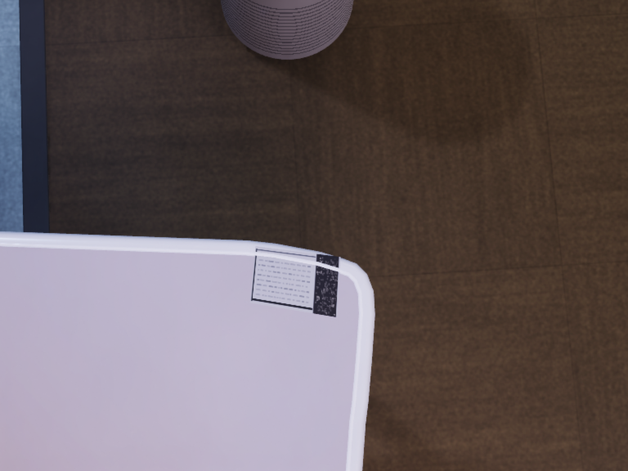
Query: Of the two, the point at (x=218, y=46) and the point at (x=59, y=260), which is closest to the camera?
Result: The point at (x=59, y=260).
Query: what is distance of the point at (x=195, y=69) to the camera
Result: 1.98 metres.
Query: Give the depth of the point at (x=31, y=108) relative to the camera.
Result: 1.96 metres.
